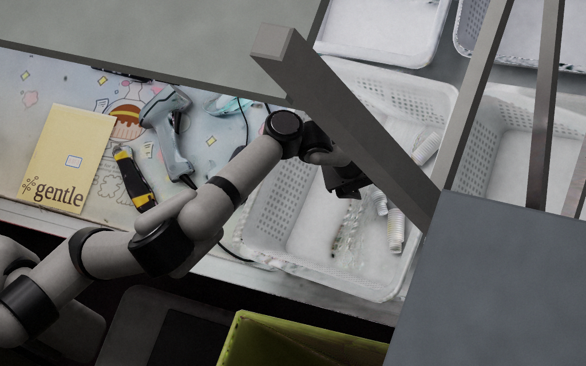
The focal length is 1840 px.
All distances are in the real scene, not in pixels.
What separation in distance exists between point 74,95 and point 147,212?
2.425 feet

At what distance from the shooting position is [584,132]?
307.1cm

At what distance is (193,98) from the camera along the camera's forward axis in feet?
11.203

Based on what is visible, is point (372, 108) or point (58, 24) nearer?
point (58, 24)

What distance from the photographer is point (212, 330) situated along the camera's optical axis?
151.74 inches

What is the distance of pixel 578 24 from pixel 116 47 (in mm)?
1254

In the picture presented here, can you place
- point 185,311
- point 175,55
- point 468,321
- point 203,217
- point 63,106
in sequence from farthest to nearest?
point 185,311, point 63,106, point 203,217, point 175,55, point 468,321

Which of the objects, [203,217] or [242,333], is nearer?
[203,217]

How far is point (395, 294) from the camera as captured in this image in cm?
301.3

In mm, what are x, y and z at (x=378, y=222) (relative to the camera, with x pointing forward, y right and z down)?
(3182, 148, 68)

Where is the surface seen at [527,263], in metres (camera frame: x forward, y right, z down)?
(1.928, 0.245, 0.085)

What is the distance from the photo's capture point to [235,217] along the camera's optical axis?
10.807ft

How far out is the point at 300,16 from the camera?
80.89 inches

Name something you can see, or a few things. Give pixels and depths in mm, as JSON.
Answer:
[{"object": "small white bottle", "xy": [380, 203], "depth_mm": 3172}, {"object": "grey barcode scanner", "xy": [162, 104], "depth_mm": 3361}, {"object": "flat yellow rectangle", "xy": [64, 154], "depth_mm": 3468}]

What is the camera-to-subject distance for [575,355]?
6.149ft

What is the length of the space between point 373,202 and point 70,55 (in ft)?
3.642

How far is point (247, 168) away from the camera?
2.893 m

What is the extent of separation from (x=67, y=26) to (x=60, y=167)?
1.310 meters
